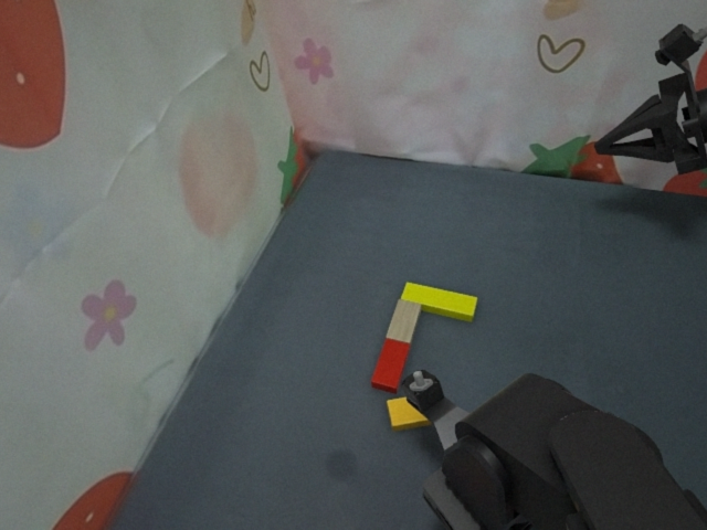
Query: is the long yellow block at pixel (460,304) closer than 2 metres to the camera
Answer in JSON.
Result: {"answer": true}
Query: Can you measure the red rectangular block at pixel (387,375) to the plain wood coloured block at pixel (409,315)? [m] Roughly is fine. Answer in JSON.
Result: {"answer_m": 0.09}
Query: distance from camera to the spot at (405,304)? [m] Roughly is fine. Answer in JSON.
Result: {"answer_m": 0.62}
